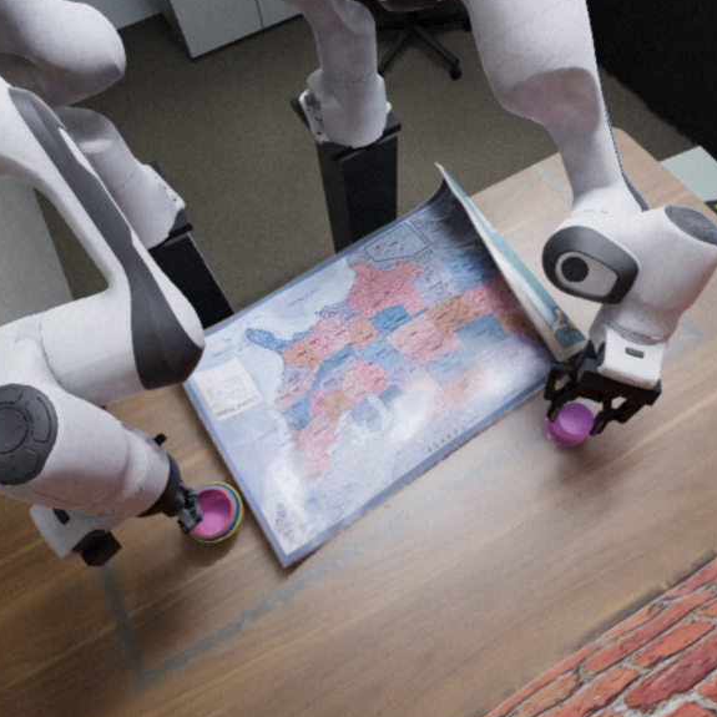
Does the spot at pixel [423, 369] appear deeper in the image than the spot at pixel [710, 692]? Write 1 for yes and 0 for no.
1

What is the distance between the camera and the map at [369, 364]? No need to be exact.
Around 34 inches

what is distance of the spot at pixel [374, 657] to the camera
No need to be exact.
Around 27 inches

What's the 3D distance the spot at pixel [710, 692] to the map at [369, 364]? No need to be exact.
Around 24 inches

